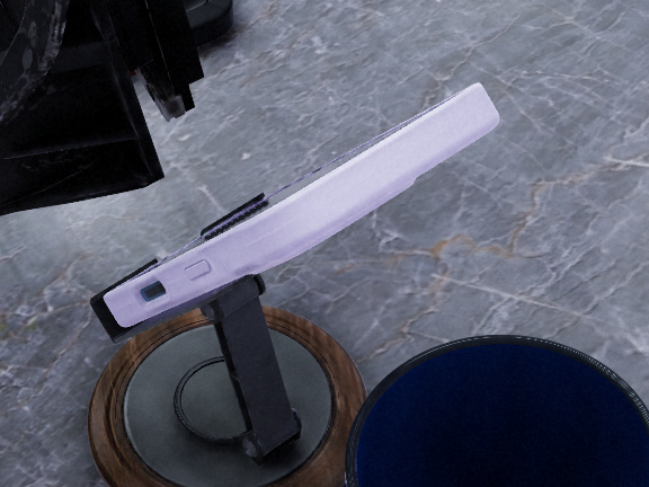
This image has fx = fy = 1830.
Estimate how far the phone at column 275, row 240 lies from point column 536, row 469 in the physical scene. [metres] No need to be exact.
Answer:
0.18 m.
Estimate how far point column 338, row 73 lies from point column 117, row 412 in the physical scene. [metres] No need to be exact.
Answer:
0.19 m.
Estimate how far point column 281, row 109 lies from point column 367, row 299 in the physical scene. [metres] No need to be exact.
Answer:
0.10 m.
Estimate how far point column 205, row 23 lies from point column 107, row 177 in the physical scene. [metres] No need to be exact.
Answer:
0.19 m.
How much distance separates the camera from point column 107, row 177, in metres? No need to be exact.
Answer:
0.57 m.
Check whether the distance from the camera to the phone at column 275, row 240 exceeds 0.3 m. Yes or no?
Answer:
Yes.
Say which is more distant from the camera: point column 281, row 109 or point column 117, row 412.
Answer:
Point column 281, row 109.
